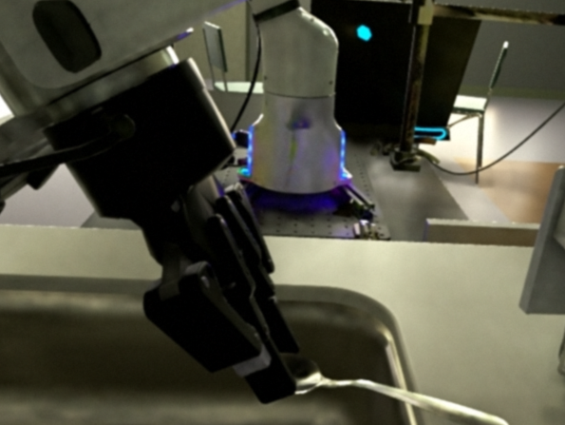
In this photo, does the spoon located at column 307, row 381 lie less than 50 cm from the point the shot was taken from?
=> yes
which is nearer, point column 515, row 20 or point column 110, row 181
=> Point column 110, row 181, it seems.
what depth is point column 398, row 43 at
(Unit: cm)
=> It's 128.1 cm away.
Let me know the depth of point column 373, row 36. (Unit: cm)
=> Estimated at 127.2 cm.
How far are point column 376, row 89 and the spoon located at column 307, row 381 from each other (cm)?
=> 114.3 cm or so.
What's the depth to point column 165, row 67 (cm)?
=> Depth: 25.3 cm.
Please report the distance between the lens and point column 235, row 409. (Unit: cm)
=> That's 48.3 cm.
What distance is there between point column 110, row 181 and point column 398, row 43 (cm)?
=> I'd say 114.6 cm.
